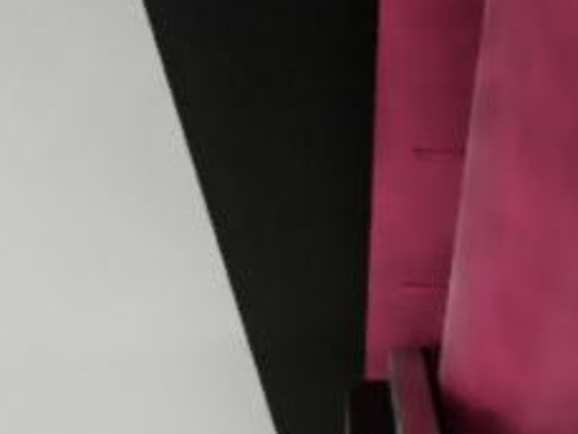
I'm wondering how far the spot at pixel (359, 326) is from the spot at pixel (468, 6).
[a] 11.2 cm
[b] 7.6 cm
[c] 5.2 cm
b
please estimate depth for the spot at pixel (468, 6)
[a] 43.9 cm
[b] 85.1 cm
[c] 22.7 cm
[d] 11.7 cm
d
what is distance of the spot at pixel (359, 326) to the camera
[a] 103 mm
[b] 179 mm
b
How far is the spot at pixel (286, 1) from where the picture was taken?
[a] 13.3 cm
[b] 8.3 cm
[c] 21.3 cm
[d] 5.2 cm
a
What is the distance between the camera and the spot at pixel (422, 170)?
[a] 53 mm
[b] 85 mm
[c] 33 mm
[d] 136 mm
d
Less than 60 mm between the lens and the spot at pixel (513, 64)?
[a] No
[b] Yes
a
